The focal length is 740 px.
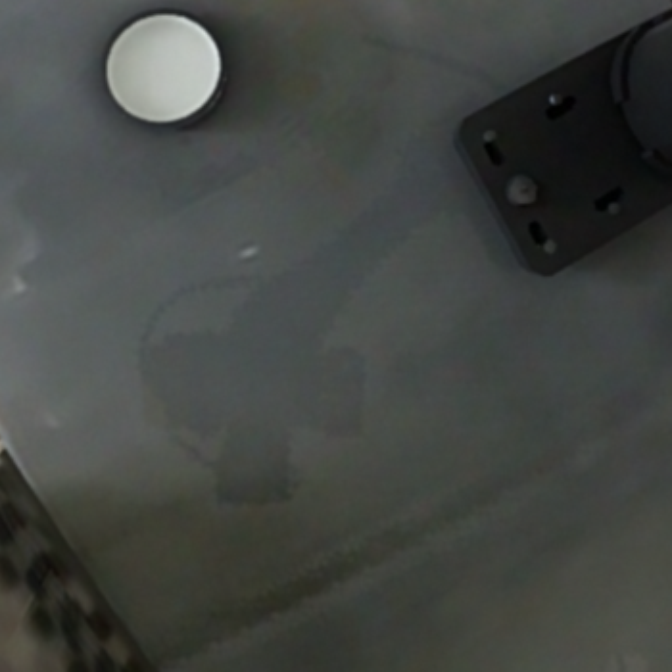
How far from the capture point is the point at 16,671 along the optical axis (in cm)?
30.7

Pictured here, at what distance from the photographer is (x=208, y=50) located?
0.923 ft

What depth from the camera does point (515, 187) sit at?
0.906ft

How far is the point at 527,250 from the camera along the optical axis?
0.927ft

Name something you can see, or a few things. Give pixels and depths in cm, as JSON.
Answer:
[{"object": "jar lid", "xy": [166, 85], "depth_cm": 28.2}]

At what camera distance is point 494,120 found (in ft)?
0.90

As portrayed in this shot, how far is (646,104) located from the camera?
261mm

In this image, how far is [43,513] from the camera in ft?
1.27

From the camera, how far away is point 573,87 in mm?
277
